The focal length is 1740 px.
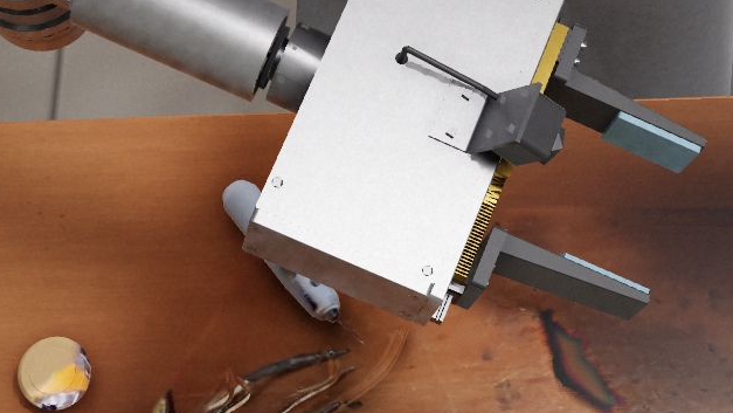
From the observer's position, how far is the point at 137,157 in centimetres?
102.0

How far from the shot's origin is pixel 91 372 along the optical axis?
0.97m

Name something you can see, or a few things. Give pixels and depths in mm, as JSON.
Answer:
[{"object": "round beige disc", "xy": [63, 365], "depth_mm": 960}]

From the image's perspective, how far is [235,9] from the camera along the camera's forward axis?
0.71m

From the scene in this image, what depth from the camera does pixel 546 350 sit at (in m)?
0.93

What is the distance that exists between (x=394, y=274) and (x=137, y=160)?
1.192ft

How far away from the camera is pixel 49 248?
3.299 feet

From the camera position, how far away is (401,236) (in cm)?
69.4

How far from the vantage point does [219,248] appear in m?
0.99

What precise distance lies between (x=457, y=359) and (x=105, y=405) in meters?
0.19

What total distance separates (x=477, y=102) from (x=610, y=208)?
26.6 cm

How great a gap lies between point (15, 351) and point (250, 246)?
30.6cm

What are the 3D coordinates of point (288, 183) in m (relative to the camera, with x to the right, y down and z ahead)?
(-0.031, -0.009, 0.694)

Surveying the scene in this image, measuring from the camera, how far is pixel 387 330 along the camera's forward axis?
3.127 feet

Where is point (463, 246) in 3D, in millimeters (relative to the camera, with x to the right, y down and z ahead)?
(39, 16, 697)
